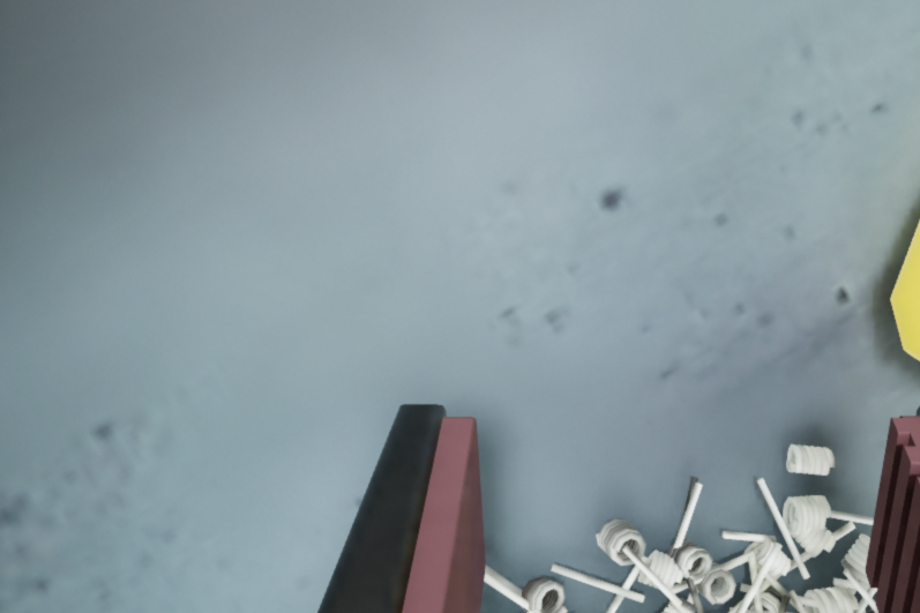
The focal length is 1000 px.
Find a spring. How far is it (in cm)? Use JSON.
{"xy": [802, 509], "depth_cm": 13.2}
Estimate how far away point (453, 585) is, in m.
0.077
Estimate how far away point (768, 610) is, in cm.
13.4
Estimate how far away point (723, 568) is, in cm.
13.1
